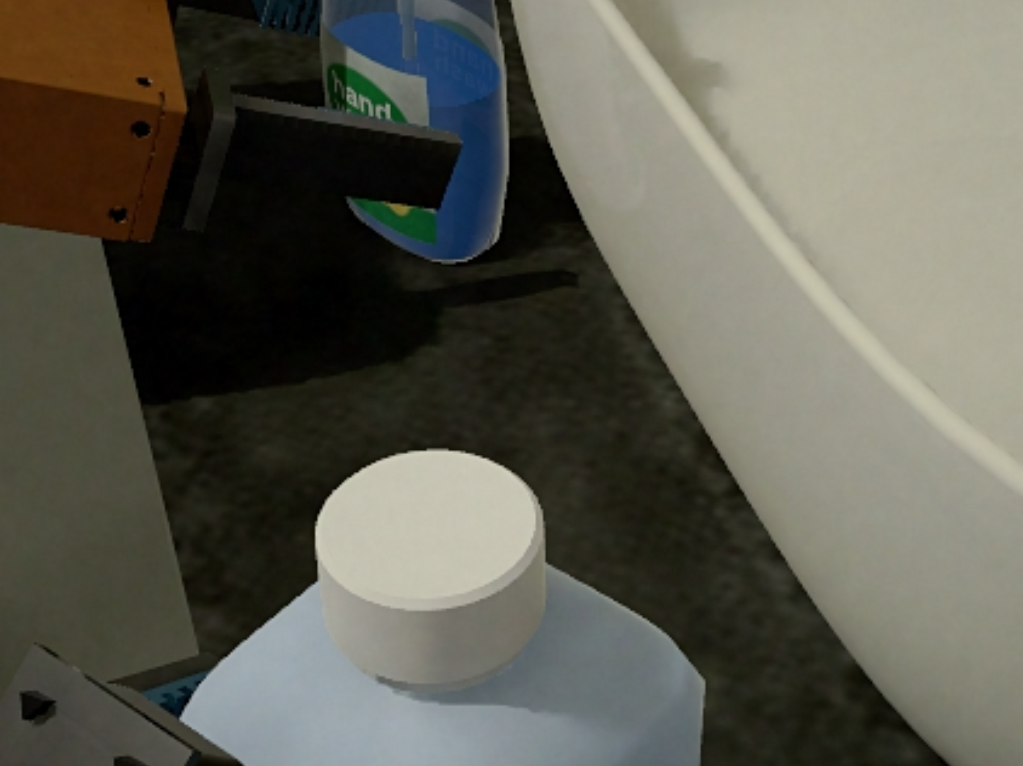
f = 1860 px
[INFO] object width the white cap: 3 centimeters
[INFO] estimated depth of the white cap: 26 centimeters
